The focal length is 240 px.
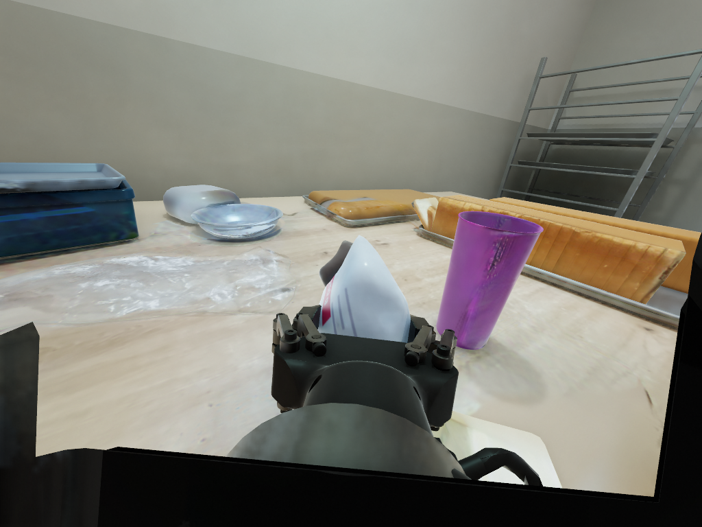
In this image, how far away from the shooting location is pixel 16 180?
1.277 feet

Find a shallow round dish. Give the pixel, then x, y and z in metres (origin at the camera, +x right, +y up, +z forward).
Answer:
(210, 220), at (-0.373, 0.114, 0.648)

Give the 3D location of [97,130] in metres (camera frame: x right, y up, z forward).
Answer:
(-0.770, 0.402, 0.737)

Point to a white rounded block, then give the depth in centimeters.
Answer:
(190, 202), 62.6 centimeters

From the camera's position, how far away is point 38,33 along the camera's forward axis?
62.1 cm

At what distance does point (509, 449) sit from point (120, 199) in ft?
2.337

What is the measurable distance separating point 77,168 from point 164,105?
1.106ft

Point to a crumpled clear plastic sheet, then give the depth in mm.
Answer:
(213, 289), 364 mm

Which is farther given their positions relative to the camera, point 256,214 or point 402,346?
point 256,214

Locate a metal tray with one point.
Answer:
(669, 313)

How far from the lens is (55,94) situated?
672mm

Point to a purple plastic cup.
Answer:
[467, 291]

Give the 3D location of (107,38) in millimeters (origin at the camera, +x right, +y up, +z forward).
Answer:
(-678, 628, 679)

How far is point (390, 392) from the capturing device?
7.9 cm

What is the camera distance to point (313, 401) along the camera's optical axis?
82 millimetres

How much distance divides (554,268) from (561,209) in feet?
0.873

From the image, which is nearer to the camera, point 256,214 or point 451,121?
point 256,214

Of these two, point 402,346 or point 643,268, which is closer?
point 402,346

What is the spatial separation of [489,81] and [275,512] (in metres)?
1.988

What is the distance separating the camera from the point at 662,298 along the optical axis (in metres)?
0.462

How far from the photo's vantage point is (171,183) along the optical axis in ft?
2.886

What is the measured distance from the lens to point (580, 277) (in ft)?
1.554

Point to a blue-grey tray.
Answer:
(88, 178)
